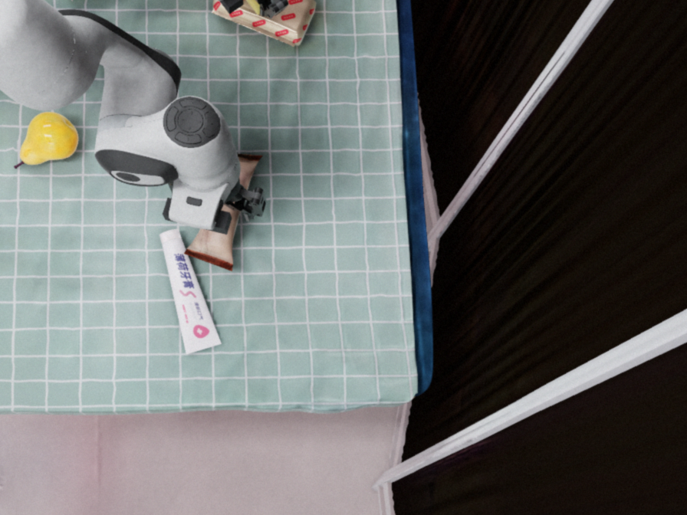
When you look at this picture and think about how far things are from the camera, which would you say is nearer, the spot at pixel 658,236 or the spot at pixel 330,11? the spot at pixel 658,236
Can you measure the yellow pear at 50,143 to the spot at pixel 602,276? 3.0 feet
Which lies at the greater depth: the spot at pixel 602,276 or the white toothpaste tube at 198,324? the white toothpaste tube at 198,324
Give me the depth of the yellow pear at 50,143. 6.1 feet
